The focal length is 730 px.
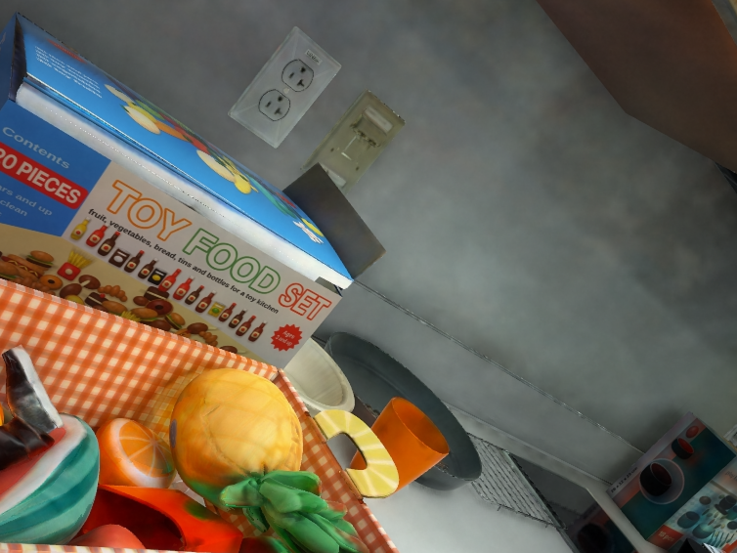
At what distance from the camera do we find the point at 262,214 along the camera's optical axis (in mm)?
545

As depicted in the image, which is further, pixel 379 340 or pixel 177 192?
pixel 379 340

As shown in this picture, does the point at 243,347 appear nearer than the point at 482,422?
Yes

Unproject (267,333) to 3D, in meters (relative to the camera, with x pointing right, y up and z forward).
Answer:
(-0.080, -0.045, 0.578)

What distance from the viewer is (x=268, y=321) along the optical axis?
0.572 m

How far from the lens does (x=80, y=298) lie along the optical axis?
0.503 metres

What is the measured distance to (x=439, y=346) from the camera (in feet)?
3.548

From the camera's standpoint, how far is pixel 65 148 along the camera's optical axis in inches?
17.58

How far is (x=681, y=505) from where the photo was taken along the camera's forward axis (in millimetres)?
1352

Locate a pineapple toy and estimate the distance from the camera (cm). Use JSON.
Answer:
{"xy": [241, 472], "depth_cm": 43.7}

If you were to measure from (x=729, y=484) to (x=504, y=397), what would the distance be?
0.516 m

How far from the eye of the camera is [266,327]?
574mm

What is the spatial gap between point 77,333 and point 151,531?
12.7 cm

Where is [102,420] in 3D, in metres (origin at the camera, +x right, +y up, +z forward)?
(-0.171, -0.093, 0.468)

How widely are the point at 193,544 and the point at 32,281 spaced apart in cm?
22.0

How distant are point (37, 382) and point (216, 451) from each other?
0.355 feet

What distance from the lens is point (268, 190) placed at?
63.5 cm

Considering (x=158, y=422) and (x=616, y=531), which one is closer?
(x=158, y=422)
